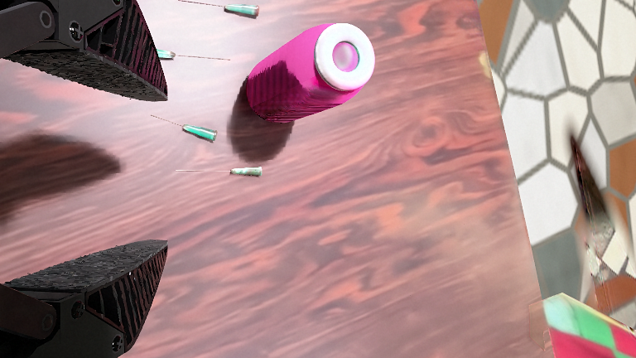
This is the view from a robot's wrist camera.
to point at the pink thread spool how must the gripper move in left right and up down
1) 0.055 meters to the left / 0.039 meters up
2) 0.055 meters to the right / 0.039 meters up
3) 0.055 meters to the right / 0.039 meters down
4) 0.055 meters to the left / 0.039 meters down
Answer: 2
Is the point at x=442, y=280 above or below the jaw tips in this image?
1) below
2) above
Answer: 1
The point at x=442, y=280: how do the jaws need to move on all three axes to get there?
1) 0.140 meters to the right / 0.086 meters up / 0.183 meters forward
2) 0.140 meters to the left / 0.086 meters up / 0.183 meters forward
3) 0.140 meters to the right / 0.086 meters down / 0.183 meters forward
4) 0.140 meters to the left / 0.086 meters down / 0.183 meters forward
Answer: 3
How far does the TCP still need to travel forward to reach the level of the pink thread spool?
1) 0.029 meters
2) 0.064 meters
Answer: 1
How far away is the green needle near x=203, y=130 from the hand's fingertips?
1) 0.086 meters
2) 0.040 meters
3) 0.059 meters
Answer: 1
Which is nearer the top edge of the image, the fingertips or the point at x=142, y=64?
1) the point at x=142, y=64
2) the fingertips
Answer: 1
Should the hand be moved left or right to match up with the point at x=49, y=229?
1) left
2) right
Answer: 1
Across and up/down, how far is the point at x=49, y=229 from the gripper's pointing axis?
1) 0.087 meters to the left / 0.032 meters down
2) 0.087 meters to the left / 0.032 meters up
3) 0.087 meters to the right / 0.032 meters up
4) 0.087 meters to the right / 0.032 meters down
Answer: 1
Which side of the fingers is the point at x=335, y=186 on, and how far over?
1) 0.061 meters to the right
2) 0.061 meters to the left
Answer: 1
